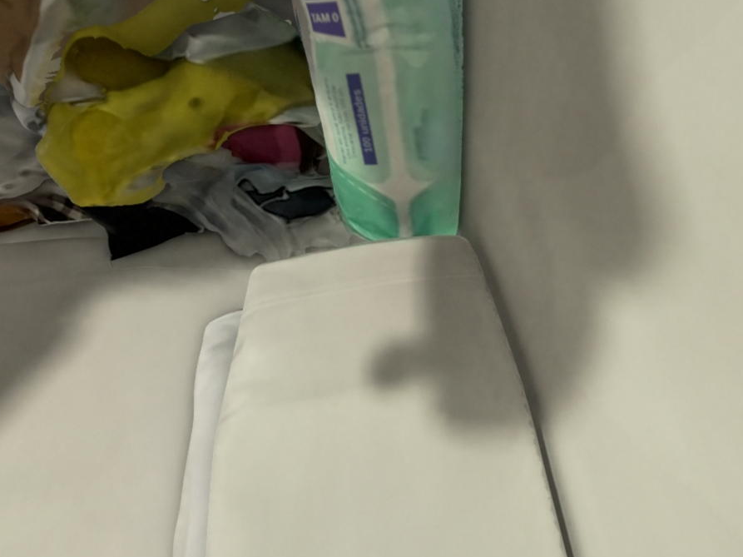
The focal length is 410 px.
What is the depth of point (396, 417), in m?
0.222
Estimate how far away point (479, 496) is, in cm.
20.4
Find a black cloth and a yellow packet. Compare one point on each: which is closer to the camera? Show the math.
Black cloth: at (126, 223), depth ≈ 37.7 cm
Yellow packet: at (96, 113), depth ≈ 30.8 cm
Compare the depths: 30.8 < 37.7
Closer to the camera: yellow packet
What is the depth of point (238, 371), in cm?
26.7
